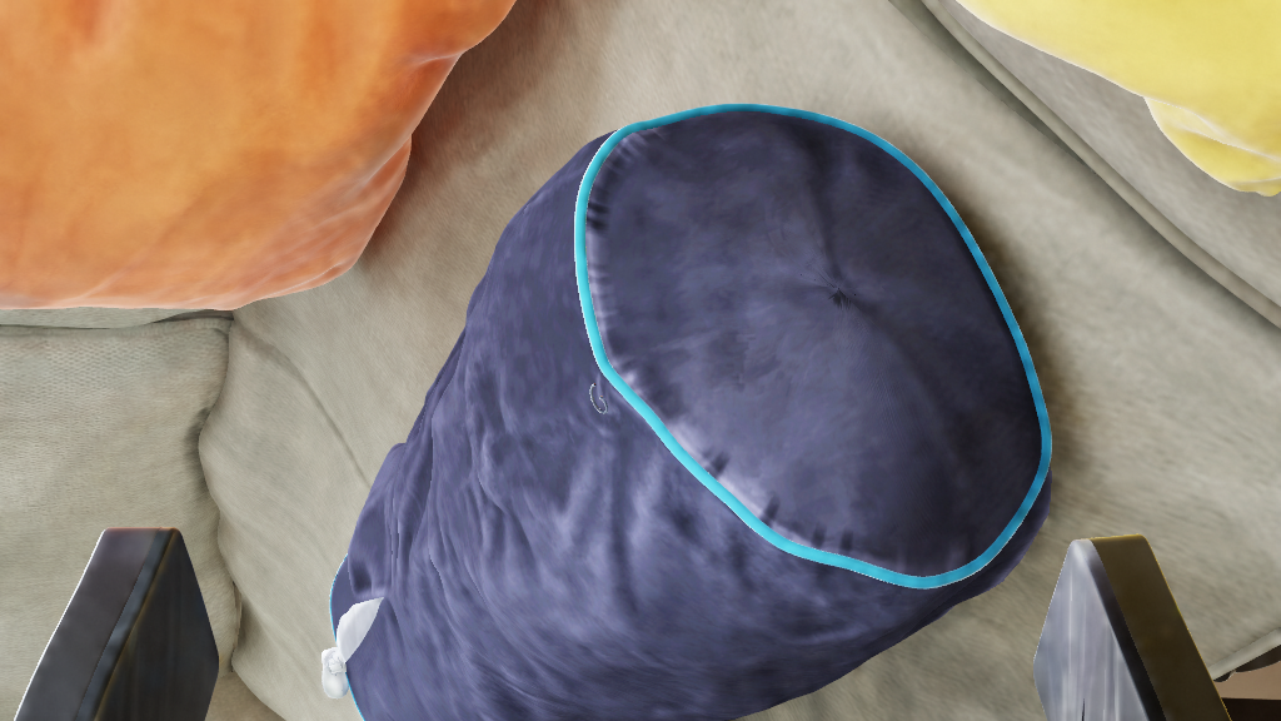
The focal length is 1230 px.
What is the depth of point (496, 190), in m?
0.593
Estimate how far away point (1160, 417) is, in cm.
35.9
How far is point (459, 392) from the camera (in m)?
0.410
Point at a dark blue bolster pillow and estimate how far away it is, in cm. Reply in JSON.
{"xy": [678, 416], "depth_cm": 32.5}
